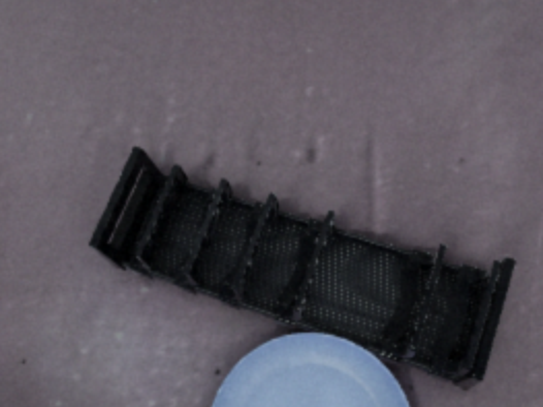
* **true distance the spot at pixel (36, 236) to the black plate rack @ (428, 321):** 44.6 centimetres
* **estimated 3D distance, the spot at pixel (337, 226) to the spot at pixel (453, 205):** 12.5 centimetres
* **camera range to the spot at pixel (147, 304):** 71.2 centimetres
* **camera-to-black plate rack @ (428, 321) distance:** 66.4 centimetres
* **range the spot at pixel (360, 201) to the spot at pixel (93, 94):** 35.4 centimetres
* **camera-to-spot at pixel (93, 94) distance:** 82.0 centimetres
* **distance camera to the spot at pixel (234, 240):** 71.9 centimetres
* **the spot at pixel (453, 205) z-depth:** 71.6 centimetres
